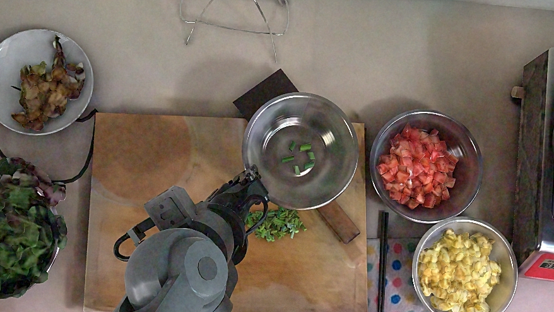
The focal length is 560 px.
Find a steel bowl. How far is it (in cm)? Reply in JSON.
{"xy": [262, 131], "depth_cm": 82.2}
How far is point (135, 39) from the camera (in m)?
0.94
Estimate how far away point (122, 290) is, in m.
0.86
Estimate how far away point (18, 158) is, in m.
0.86
